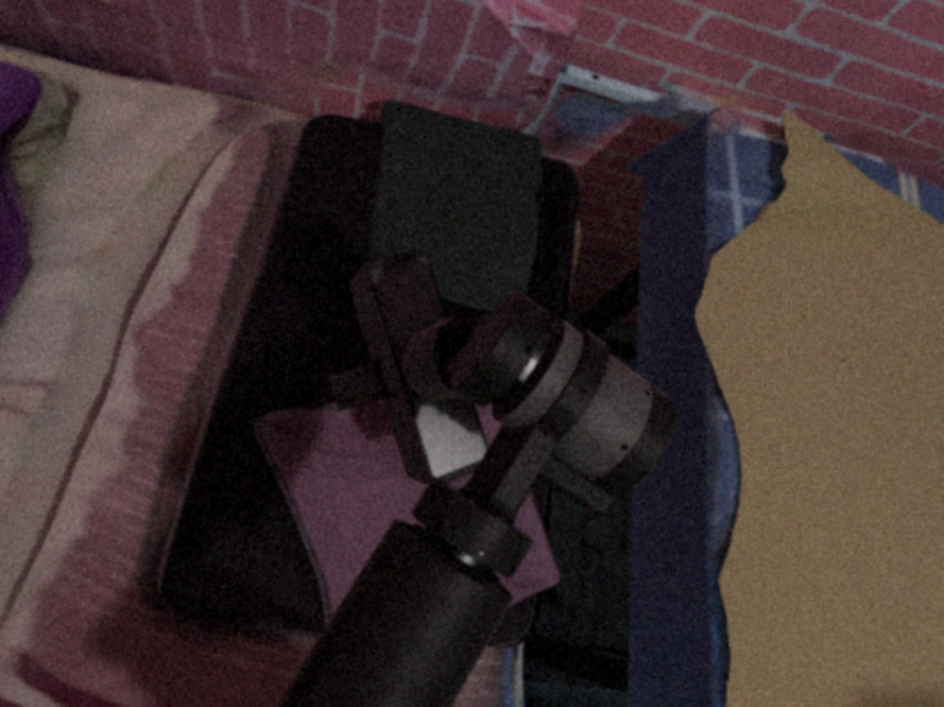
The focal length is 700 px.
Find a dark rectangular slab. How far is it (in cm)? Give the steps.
Position in the image: (325, 242)
Edges: (239, 625), (328, 114)
Size in the image = √((328 - 239)² + (625 - 114)²) = 519 px
True size ≈ 48.1 cm
Distance from the camera = focal length · true size / size in the image = 700 · 48.1 / 519 = 64.9 cm
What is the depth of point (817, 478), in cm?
58.7
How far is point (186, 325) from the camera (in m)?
0.650
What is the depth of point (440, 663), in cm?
28.9
